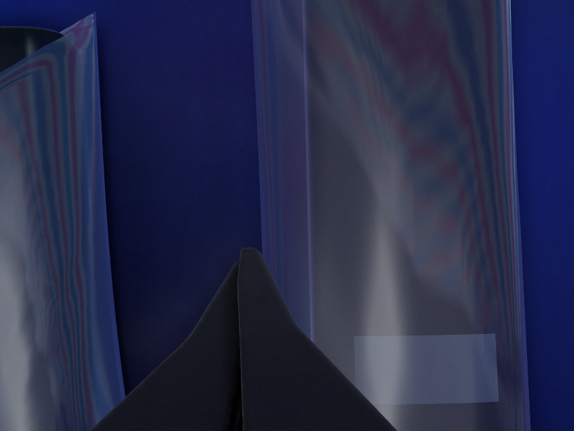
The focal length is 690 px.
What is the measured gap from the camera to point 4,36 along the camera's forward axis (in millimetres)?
131

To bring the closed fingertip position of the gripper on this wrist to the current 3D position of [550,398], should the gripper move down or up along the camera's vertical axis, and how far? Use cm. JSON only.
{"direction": "down", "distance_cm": 2.6}

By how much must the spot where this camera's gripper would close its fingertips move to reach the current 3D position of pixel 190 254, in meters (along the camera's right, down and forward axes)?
(-0.013, -0.004, 0.018)

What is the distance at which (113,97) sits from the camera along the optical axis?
151 millimetres

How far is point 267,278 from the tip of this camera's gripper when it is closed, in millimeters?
22

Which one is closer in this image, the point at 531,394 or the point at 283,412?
the point at 283,412

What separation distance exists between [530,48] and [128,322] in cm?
10.7

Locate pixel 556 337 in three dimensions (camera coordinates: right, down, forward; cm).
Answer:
(5.7, 2.6, 14.8)

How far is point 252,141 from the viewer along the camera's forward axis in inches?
5.94

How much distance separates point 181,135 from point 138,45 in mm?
23

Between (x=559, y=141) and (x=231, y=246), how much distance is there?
75mm

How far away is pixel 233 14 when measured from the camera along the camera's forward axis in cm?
15.4

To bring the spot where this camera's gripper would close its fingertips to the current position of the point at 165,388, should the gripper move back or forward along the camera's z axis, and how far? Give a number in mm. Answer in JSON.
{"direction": "back", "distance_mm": 49}

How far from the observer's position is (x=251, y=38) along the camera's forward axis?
0.153m

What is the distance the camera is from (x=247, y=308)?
0.317 feet

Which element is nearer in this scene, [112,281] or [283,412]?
[283,412]

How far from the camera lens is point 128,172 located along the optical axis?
0.490ft

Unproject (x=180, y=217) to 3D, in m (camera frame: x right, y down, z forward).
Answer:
(-0.023, 0.001, 0.149)

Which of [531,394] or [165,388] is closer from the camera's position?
[165,388]

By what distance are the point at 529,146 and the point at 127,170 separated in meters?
0.088

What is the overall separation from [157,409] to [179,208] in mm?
77

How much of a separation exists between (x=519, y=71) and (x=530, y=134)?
0.047 feet

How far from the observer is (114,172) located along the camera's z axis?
0.489 feet

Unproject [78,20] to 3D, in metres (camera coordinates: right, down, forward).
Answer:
(-0.047, -0.044, 0.153)

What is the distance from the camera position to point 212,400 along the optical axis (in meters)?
0.078
